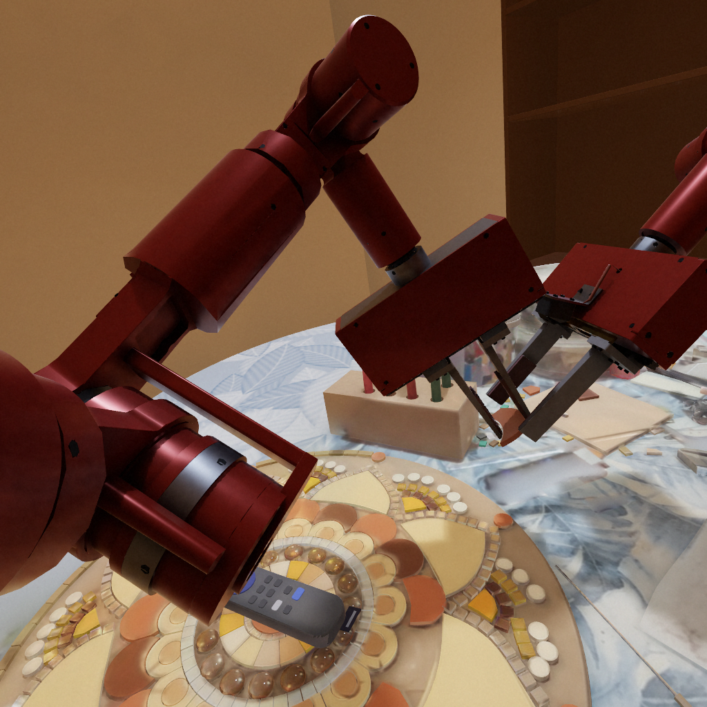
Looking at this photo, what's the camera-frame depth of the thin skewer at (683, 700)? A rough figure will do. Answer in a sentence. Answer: The z-distance from the camera to the thin skewer at (683, 700) is 30 centimeters.
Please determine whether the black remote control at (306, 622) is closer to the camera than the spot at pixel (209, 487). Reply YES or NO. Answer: NO
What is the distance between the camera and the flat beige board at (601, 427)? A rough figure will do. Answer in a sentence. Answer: Relative to the camera, the flat beige board at (601, 427) sits at a depth of 59 centimeters.
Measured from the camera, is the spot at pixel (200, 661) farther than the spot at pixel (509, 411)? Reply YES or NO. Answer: NO
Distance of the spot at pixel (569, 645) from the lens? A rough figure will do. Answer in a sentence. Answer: From where the picture was taken, the spot at pixel (569, 645) is about 33 centimeters away.
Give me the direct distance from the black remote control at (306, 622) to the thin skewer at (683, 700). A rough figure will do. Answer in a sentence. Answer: The real-world distance between the black remote control at (306, 622) and the thin skewer at (683, 700) is approximately 27 centimeters.
